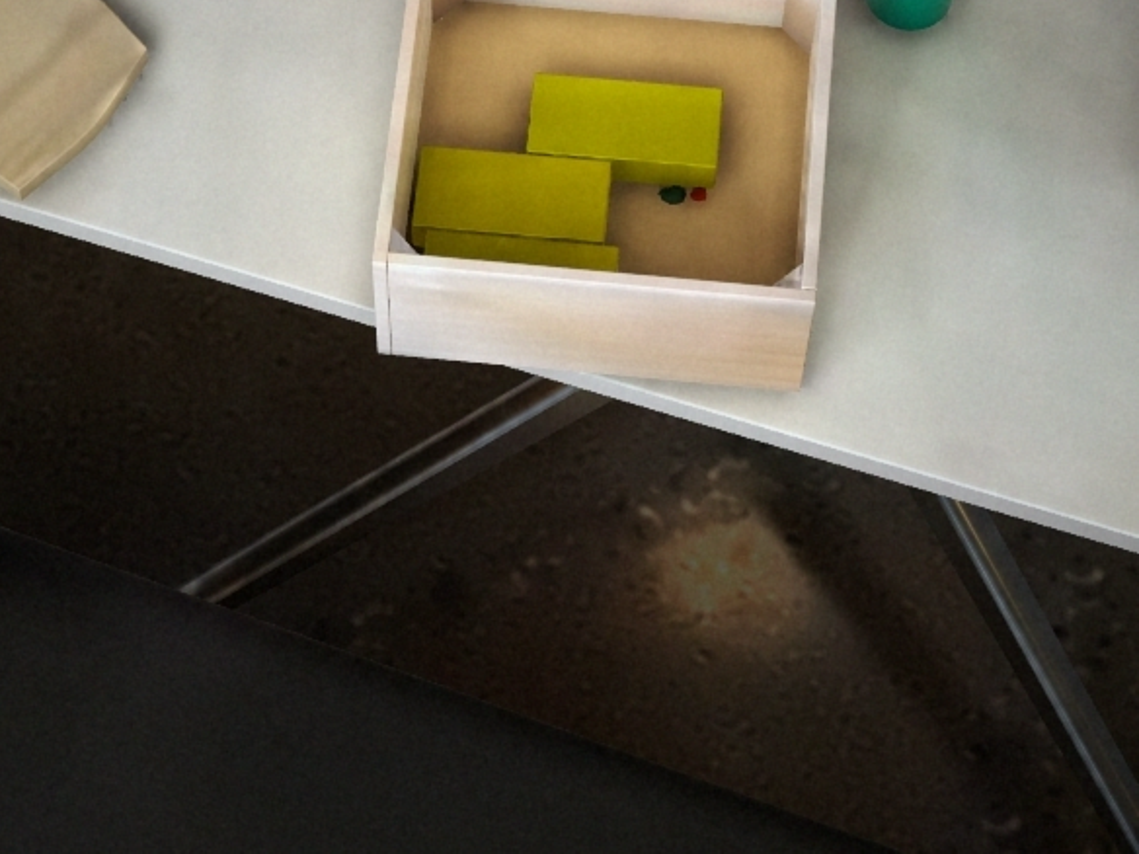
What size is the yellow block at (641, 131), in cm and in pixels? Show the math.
Physical size ≈ 6.0 cm
Endpoints: (528, 122), (719, 138)
Size in pixels = sqrt((719 - 528)^2 + (138 - 122)^2) = 192 px
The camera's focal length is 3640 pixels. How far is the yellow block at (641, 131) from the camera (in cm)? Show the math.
Distance from the camera = focal length * physical size / size in pixels = 3640 * 6.0 / 192 = 113.8 cm
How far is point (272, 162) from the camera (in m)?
1.172
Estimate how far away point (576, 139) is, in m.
1.149
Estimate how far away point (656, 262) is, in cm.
114.6
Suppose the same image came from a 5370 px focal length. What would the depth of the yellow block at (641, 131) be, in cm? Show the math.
Distance from the camera = focal length * physical size / size in pixels = 5370 * 6.0 / 192 = 167.8 cm
